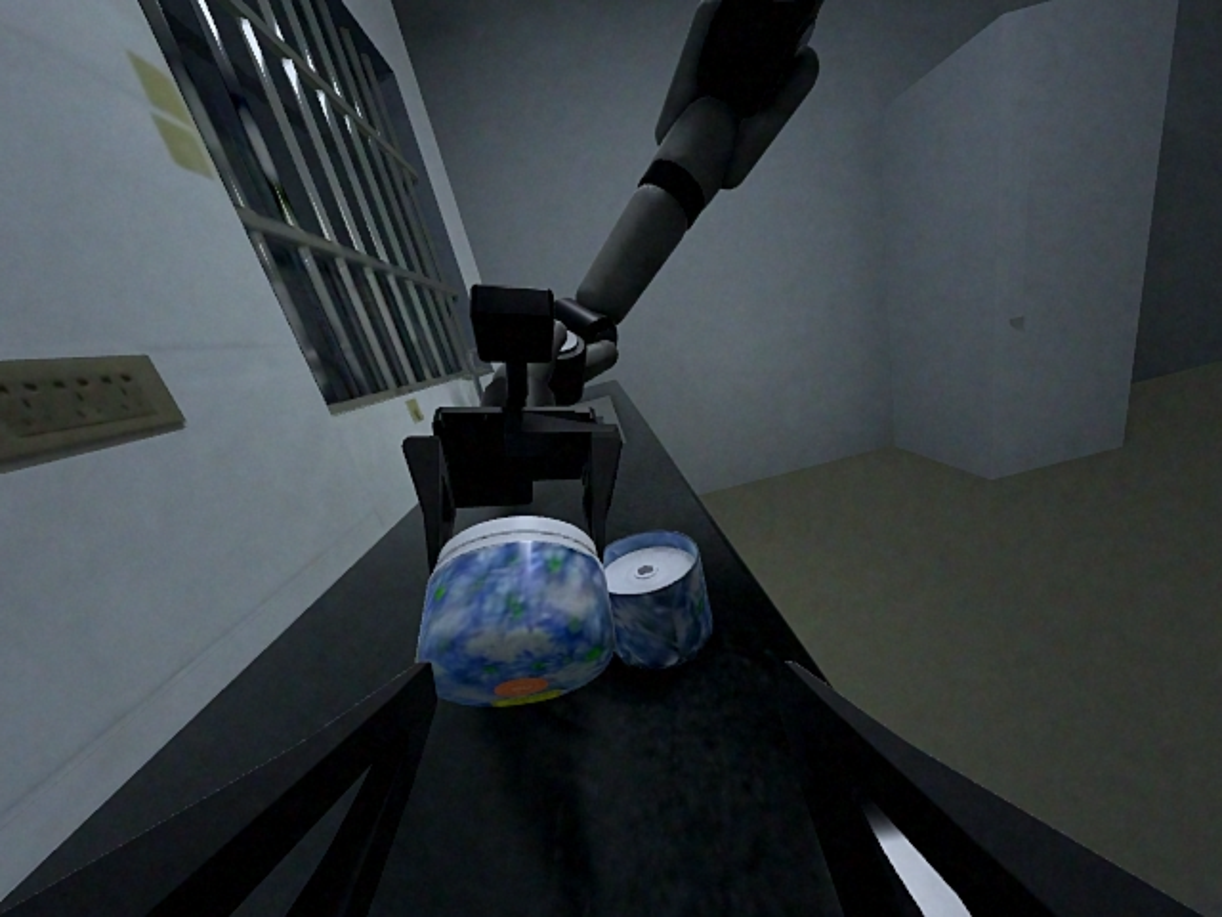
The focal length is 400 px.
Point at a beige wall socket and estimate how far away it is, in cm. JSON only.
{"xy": [77, 394], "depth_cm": 35.4}
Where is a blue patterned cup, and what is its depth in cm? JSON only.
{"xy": [655, 633], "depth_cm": 28.5}
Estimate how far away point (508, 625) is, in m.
0.151
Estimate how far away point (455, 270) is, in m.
1.713
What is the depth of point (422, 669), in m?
0.098
